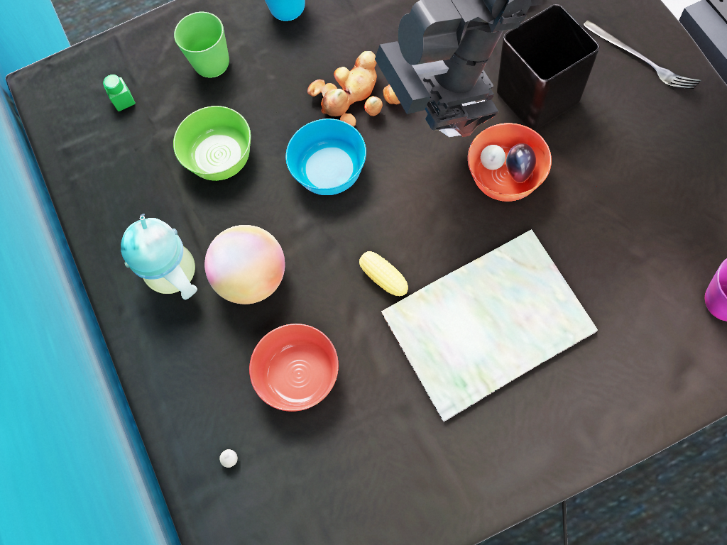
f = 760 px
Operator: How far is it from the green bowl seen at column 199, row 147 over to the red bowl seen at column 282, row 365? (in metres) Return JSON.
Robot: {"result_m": 0.374}
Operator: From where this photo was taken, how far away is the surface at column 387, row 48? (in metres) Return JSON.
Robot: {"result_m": 0.923}
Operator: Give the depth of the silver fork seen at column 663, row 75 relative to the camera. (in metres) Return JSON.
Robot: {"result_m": 1.158}
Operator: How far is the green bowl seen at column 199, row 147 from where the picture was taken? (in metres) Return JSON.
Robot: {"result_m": 1.172}
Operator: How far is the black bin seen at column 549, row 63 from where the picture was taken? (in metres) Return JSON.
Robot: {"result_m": 1.173}
